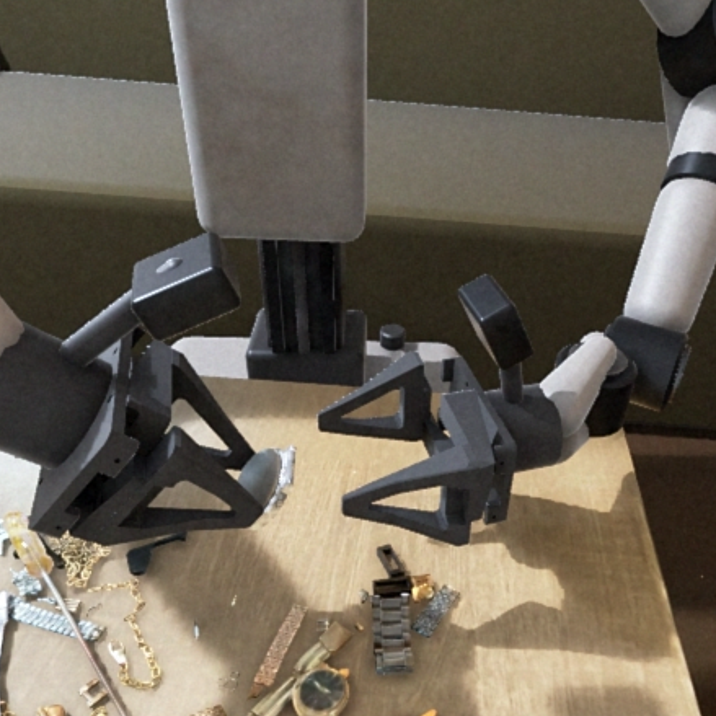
[INFO] distance between the wide grey steel watch band at column 397, row 617 and the long yellow handled screwdriver at column 39, row 561: 227 millimeters
[INFO] distance between the surface at column 198, row 599 and the small gold watch at column 315, row 710: 116 millimeters
[INFO] the long yellow handled screwdriver at column 39, row 561 camera distance: 463 millimeters
[INFO] the surface at column 618, row 206 to the surface at column 400, row 80 dist: 696 millimeters
